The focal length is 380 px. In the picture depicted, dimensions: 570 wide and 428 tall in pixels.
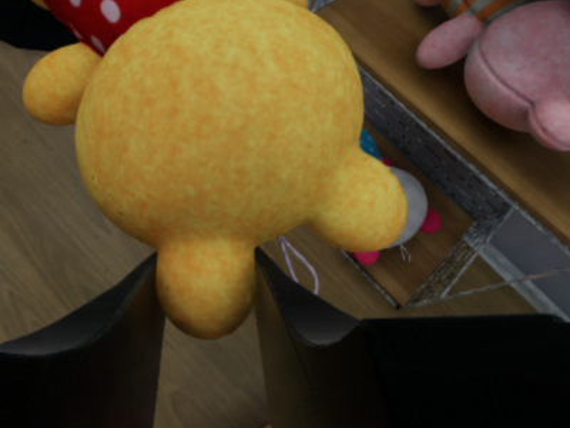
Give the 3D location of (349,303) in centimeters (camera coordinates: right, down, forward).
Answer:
(7.7, 11.9, 52.8)

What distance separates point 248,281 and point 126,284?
40 millimetres

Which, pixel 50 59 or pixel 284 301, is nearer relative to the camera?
pixel 284 301

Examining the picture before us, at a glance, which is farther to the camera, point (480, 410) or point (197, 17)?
point (197, 17)

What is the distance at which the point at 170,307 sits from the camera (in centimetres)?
12.0

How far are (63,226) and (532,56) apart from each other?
48.5 centimetres

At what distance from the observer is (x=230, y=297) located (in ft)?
0.395

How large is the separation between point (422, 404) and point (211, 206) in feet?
0.301

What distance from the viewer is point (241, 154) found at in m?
0.111

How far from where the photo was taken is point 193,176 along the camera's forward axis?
0.109 metres

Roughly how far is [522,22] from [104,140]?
291 millimetres

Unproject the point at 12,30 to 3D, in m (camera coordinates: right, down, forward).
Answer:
(-0.411, -0.273, 0.513)

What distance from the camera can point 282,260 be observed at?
1.709 ft

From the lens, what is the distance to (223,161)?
0.360ft

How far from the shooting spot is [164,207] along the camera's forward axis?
0.113 m

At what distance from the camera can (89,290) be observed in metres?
0.431

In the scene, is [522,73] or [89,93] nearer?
[89,93]
